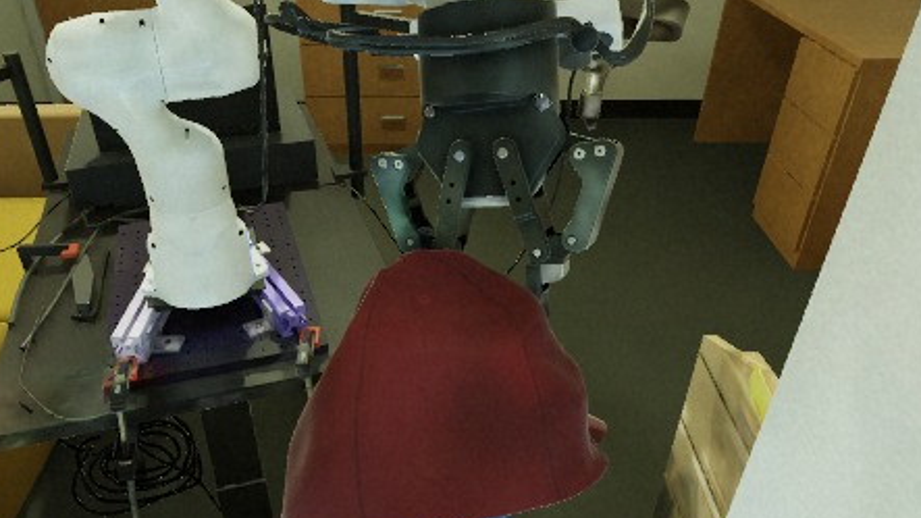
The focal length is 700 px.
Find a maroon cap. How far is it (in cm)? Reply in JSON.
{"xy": [489, 437], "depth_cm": 30.3}
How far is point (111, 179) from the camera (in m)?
1.36
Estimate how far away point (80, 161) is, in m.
1.36
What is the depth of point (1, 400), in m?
0.93
